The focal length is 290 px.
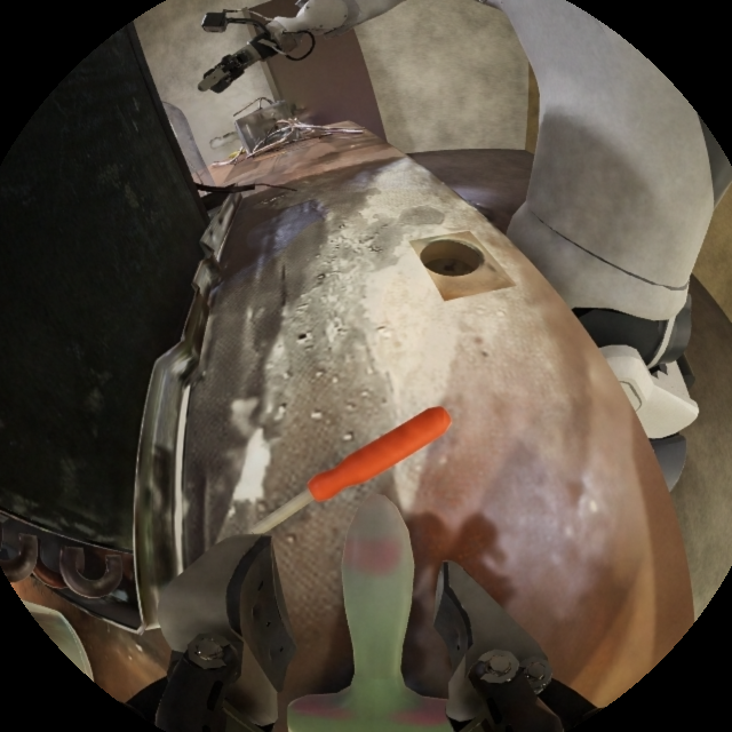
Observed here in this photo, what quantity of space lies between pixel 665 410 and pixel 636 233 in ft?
1.070

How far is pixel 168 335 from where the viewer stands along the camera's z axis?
0.175m

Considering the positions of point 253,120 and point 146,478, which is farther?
point 253,120

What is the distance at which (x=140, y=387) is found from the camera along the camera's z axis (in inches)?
5.33

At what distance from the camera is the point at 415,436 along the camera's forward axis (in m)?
0.124

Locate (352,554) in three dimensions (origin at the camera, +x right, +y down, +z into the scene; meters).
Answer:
(-0.005, 0.074, 0.096)

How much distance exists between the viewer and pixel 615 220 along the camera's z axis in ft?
0.489

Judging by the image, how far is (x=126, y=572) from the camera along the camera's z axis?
10.1 cm

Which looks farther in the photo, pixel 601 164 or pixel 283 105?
pixel 283 105

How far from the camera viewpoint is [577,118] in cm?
12.3

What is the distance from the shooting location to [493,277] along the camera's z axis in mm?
194

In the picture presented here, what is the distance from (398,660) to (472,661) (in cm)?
6.1

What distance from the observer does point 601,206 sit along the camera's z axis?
15.3cm

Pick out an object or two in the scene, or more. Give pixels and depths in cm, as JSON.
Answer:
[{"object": "red screwdriver", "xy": [375, 461], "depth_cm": 12.1}]

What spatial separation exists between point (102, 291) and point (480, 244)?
0.916ft

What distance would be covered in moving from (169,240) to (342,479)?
226mm

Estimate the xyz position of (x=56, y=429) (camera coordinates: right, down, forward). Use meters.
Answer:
(-0.134, 0.027, 0.070)

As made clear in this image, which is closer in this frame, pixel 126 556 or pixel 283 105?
pixel 126 556
